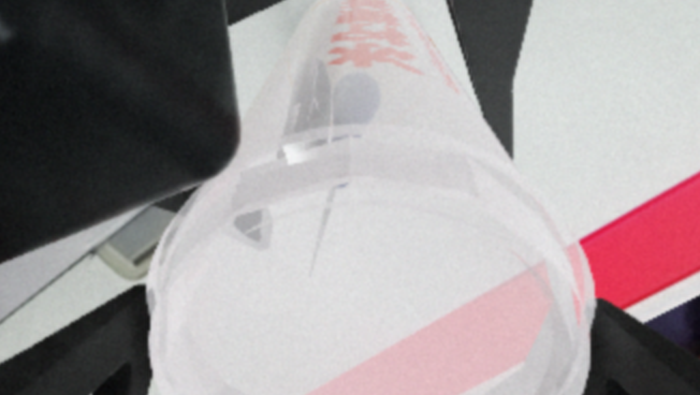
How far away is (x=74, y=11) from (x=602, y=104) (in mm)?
284

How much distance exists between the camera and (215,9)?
0.155 ft

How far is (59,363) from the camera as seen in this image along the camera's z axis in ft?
0.269

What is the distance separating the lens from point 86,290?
34.7 centimetres

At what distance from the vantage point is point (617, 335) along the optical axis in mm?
100

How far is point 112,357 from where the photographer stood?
9.8 centimetres

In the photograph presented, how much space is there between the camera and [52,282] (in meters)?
0.344

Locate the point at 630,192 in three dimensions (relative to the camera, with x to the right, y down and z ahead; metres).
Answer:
(0.143, -0.003, 0.303)

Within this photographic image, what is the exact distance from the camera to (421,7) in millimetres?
256

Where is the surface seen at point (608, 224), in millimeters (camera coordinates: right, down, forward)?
(137, 14, 313)

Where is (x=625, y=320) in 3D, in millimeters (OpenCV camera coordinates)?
(46, 21, 100)

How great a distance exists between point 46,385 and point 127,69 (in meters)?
0.062

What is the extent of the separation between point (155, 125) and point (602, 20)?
263mm

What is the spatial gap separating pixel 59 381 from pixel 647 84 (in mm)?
272

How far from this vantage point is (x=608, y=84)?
273mm

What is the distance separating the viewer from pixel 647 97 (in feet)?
0.905
